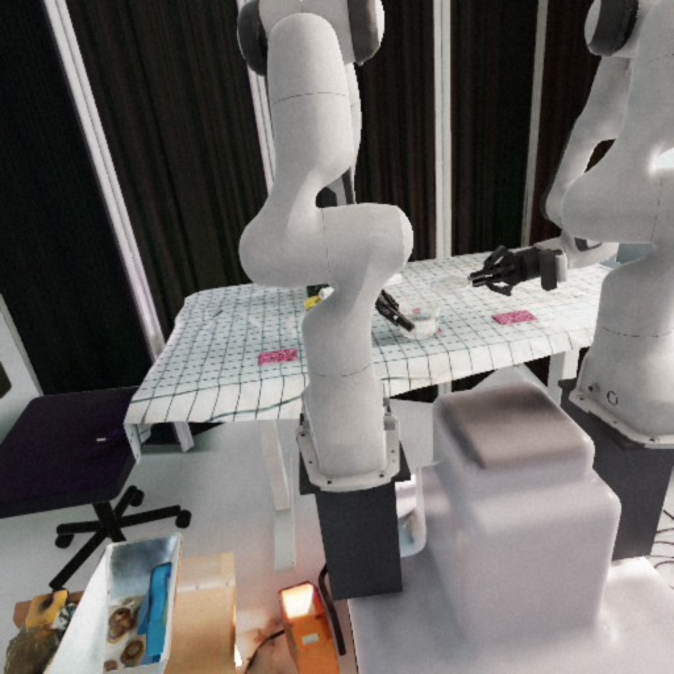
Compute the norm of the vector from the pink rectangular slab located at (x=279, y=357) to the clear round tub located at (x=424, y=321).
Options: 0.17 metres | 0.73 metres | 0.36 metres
0.36 metres
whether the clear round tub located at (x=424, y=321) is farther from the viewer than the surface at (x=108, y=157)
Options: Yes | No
No
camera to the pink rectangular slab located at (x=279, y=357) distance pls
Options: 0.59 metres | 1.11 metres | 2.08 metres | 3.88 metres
1.11 metres
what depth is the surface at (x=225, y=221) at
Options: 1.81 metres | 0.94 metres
1.81 metres
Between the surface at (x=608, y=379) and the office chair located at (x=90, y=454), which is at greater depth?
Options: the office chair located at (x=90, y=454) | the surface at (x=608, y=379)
the office chair located at (x=90, y=454)
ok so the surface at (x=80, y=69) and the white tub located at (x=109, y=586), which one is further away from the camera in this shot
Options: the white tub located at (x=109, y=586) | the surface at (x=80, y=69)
the surface at (x=80, y=69)
